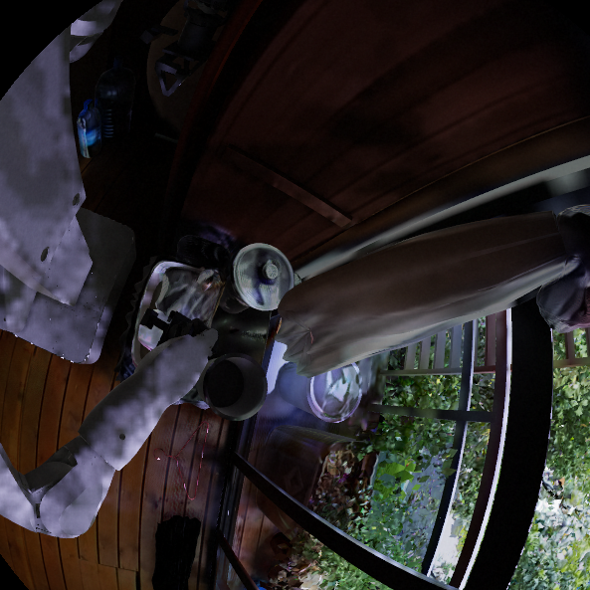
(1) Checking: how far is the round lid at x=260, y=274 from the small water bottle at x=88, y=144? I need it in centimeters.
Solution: 117.0 cm.
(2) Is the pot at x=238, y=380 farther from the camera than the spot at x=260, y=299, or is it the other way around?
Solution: The pot at x=238, y=380.
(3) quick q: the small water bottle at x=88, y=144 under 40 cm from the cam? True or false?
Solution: False.
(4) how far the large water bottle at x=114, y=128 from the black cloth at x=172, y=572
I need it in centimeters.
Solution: 210.3 cm.
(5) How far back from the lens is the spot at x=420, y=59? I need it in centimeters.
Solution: 25.6 cm.
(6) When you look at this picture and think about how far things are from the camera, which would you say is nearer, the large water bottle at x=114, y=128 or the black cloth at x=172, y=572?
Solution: The black cloth.
